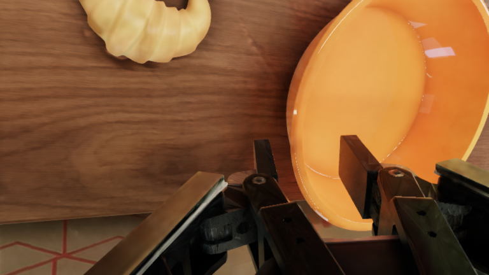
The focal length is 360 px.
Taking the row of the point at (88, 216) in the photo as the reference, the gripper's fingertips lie above it.
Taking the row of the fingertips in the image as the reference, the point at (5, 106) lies above it.
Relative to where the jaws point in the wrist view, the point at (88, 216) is 4.5 centimetres down.
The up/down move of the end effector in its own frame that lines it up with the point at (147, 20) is 6.0 centimetres up.
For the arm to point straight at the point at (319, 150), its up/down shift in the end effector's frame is 3.2 centimetres down.
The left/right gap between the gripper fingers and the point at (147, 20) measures 7.0 centimetres to the left.
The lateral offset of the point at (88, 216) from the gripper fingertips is 11.5 centimetres to the left.
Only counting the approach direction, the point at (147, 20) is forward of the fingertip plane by 1.3 centimetres.
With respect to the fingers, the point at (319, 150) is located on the right.
